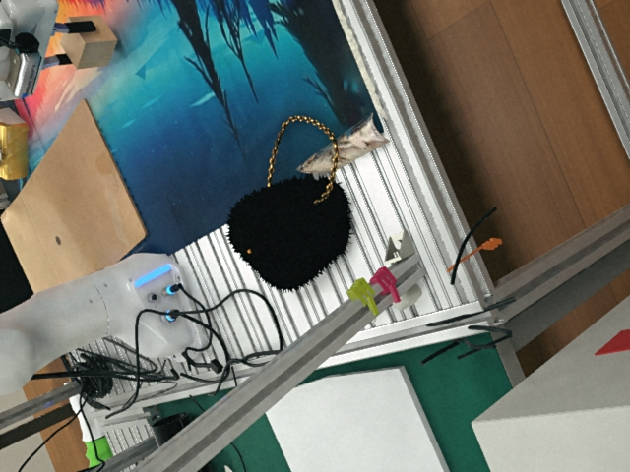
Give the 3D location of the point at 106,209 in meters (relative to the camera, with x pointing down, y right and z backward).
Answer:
(-0.050, -0.397, -1.375)

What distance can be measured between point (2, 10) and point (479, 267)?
737mm

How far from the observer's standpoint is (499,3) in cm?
157.2

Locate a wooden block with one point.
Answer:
[87, 52]

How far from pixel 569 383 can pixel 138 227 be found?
82.6cm

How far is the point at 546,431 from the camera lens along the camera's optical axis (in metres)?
0.692

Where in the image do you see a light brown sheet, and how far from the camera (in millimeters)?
(79, 205), 1450 millimeters

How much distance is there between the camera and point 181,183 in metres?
1.187

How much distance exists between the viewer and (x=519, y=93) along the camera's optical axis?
1.597 m

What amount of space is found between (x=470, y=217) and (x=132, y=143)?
2.880ft

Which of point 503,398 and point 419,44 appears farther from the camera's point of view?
point 419,44

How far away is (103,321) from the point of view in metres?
1.190

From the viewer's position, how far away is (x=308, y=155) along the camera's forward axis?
0.962 m

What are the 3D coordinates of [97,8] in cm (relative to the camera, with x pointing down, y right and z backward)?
(-38.6, -36.8, -122.1)

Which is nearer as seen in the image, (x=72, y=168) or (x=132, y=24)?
(x=132, y=24)

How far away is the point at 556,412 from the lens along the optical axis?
0.683 m

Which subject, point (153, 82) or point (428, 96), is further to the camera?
point (428, 96)

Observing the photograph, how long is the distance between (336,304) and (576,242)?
1.135 feet

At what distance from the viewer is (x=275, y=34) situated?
94.5 cm

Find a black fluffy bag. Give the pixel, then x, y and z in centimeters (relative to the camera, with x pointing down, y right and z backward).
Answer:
(307, 237), at (0.2, -0.9, -92.2)
